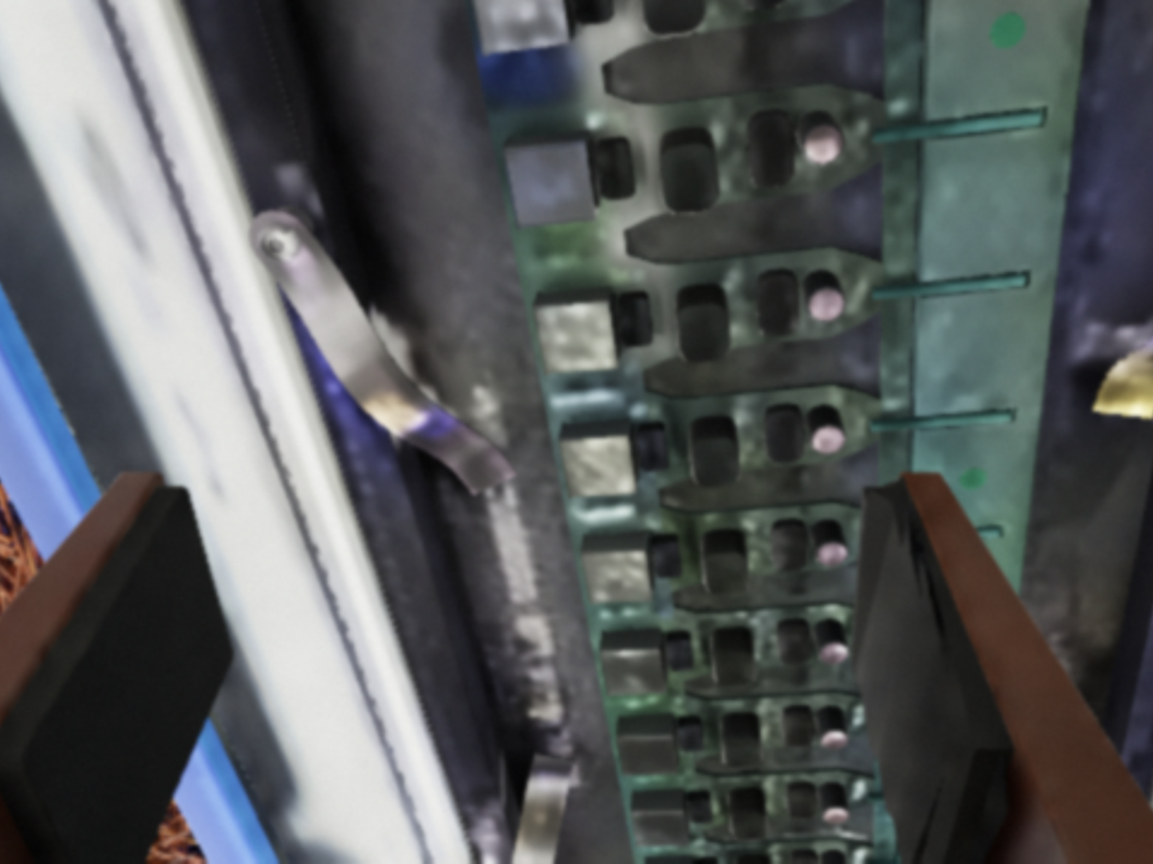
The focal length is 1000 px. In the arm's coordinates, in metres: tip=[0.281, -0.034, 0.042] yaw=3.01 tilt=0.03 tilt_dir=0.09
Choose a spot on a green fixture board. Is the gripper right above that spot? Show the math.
Green fixture board: pixel (590, 306)
Where the gripper would land: (576, 272)
Offset right in the image ≈ 0.002 m
Offset up in the image ≈ -0.003 m
Image right, in the arm's axes = (cos(yaw), sin(yaw)) = (cos(3.01), sin(3.01)) = (-0.991, 0.131)
Image up, in the arm's axes = (-sin(yaw), cos(yaw)) = (-0.131, -0.991)
Move = offset right * image right + offset up * image up = 0.002 * (-0.991, 0.131) + (-0.003) * (-0.131, -0.991) = (-0.002, 0.003) m
New position = tip + move = (0.281, -0.034) + (-0.002, 0.003) = (0.279, -0.031) m
Distance to move = sqrt((-0.002)^2 + 0.003^2) = 0.004 m
Lined up (within 0.02 m)? 0.004 < 0.02, so yes
